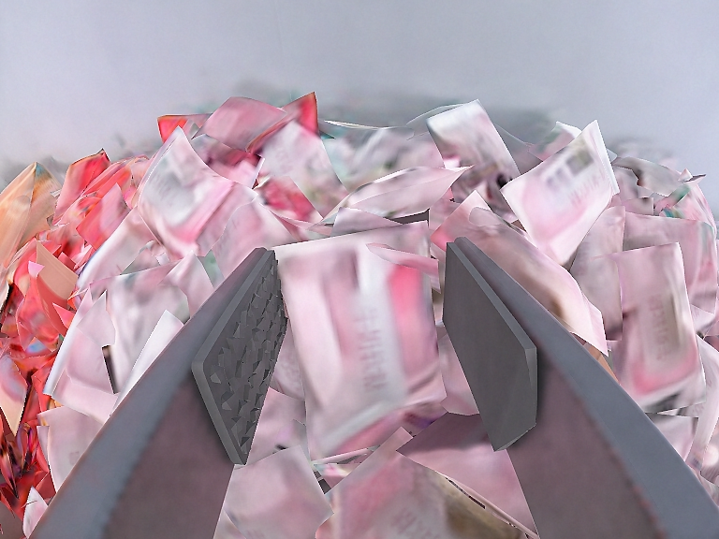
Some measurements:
**depth from camera for the spot at pixel (496,496)
Report lengths in metres. Number only.**
0.062

**I'd like to know the distance between the pale pink candy located at (359,346) and the spot at pixel (415,50). Report lengths in metres. Number only.**
0.166

**In terms of distance from the camera, does the spot at pixel (415,50) exceed the pale pink candy located at (359,346)? Answer yes or no.**
Yes.

**How far is the spot at pixel (15,385) from the spot at pixel (414,196), in metres? Number only.**
0.224

**Let me know the depth of the spot at pixel (414,196). Report lengths in metres. Number only.**
0.108

